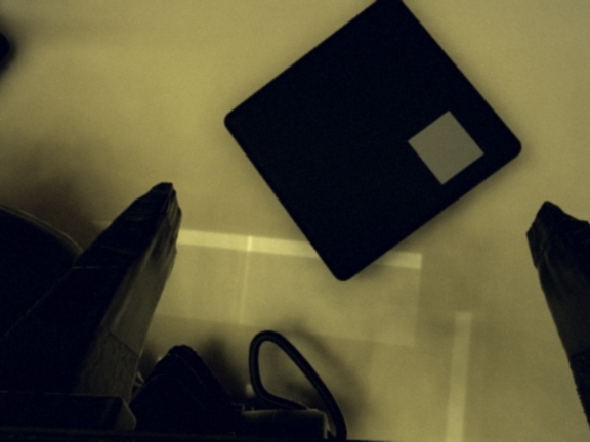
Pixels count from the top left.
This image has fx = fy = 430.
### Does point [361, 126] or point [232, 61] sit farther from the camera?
point [232, 61]

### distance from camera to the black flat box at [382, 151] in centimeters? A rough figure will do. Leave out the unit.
18

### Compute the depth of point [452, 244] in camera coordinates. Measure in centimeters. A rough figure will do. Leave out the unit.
19

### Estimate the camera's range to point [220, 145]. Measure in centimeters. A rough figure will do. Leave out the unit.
21

